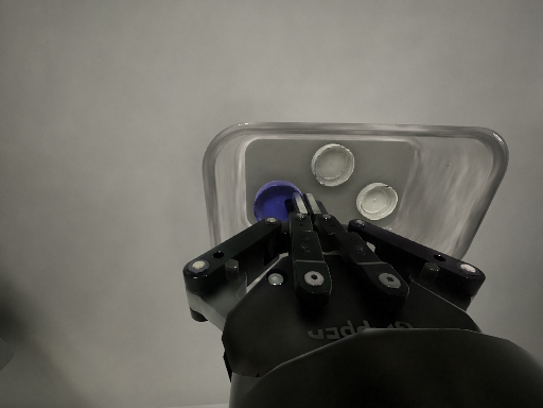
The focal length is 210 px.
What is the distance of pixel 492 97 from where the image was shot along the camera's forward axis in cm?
15.8

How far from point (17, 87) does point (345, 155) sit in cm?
23.6

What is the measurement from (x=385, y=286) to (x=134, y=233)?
20.4 cm

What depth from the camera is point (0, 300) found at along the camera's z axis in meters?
0.22

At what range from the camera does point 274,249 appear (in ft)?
0.39

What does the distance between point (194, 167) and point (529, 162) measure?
0.28 m

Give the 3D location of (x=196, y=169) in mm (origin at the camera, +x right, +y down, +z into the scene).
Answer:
(-61, -28, 171)

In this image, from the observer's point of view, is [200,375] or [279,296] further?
[200,375]

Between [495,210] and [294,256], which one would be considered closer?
[294,256]

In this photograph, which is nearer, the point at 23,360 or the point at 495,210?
the point at 495,210

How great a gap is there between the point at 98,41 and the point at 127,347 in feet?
1.02

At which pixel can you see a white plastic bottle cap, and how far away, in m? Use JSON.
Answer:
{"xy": [332, 168], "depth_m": 0.171}

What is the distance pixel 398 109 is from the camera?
0.16 m

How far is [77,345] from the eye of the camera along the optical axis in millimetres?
251

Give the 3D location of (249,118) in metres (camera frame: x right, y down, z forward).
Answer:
(-0.016, -0.064, 0.157)

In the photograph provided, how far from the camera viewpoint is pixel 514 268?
0.23m

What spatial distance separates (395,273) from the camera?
2.92 inches

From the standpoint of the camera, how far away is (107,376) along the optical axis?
0.912ft
